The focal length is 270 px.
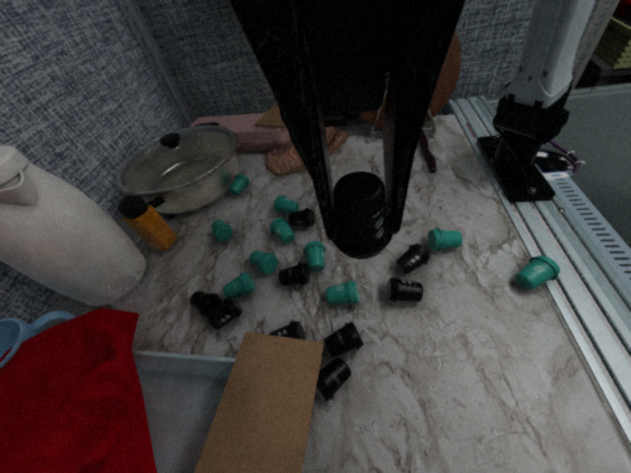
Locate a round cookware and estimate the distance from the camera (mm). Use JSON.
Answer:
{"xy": [199, 148], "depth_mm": 582}

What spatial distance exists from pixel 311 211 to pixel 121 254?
0.32m

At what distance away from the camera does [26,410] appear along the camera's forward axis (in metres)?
0.28

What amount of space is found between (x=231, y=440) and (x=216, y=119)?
2.478 ft

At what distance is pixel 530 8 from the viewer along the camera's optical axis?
59.5 centimetres

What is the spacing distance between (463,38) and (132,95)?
2.673 feet

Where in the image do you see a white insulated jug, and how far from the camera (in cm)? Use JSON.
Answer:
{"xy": [65, 219], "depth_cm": 36.4}

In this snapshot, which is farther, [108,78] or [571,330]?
[108,78]

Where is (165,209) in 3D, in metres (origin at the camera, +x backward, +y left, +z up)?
(-0.573, 0.318, 0.057)

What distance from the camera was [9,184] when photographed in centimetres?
32.1

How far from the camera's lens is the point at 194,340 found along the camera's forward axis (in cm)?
39.4

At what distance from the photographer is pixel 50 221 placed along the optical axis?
35.1 centimetres

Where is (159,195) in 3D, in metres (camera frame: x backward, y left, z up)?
(-0.525, 0.303, 0.079)

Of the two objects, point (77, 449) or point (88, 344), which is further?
point (88, 344)

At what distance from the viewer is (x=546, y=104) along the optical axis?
15.21 inches

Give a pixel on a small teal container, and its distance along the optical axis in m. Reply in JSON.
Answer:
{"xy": [528, 276], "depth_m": 0.350}

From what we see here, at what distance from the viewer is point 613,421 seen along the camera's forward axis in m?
0.27

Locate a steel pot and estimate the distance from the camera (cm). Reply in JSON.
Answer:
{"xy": [202, 192], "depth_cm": 56.3}

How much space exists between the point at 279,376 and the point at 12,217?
0.37m

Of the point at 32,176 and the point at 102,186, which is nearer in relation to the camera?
the point at 32,176

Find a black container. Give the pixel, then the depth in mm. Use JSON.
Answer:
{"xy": [369, 230], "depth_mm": 139}

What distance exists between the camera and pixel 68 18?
528mm
